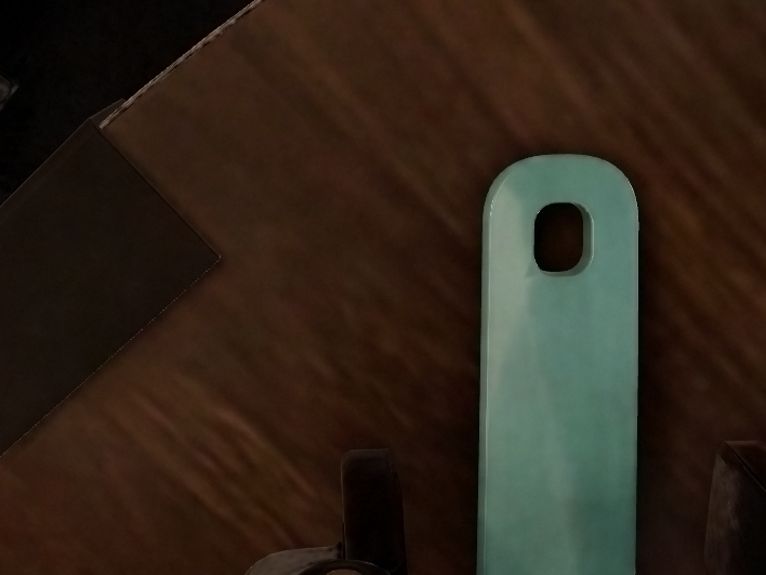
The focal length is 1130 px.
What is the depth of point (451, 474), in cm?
18.2
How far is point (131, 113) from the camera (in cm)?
16.4
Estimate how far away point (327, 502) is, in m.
0.185
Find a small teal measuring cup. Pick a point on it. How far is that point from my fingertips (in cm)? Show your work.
Where the fingertips would meet: pixel (545, 498), depth ~ 16.7 cm
Small teal measuring cup: pixel (544, 461), depth ~ 16.1 cm
Ahead = object depth - fingertip depth = 16.1 - 16.7 = -0.6 cm
Right of the fingertips ~ -0.1 cm
Down from the fingertips ~ -0.6 cm
Total distance = sqrt(ahead**2 + right**2 + down**2) = sqrt((-0.6)**2 + (-0.1)**2 + (-0.6)**2) = 0.9 cm
